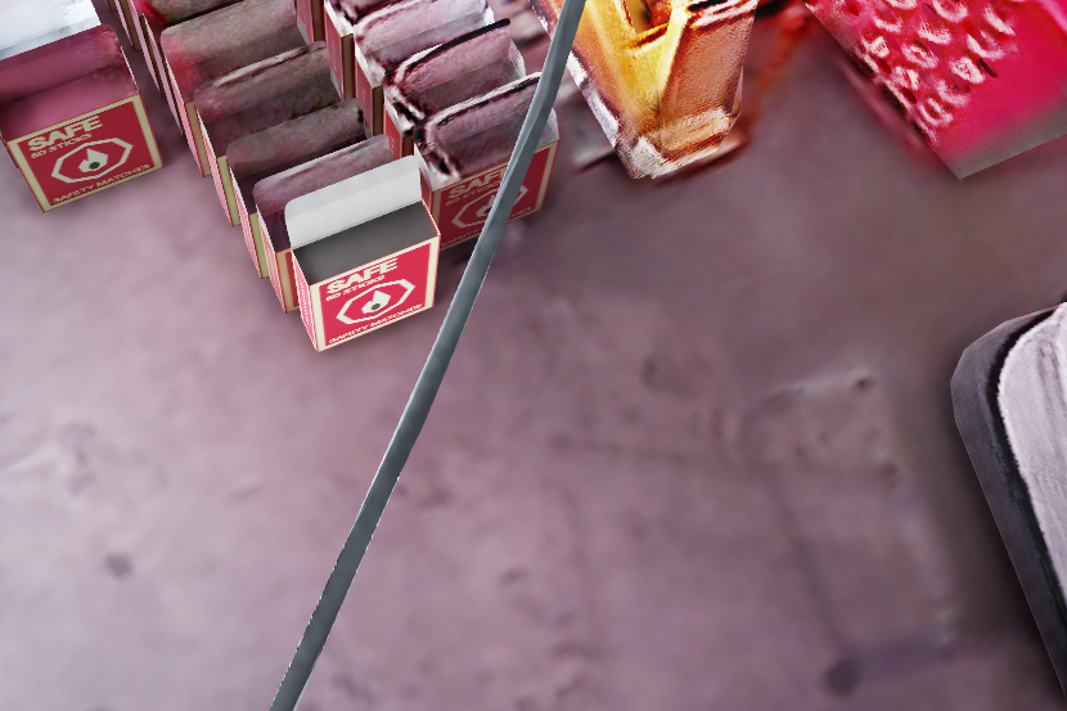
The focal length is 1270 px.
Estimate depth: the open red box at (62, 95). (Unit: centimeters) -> about 55 centimetres
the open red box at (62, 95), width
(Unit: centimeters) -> about 6 centimetres
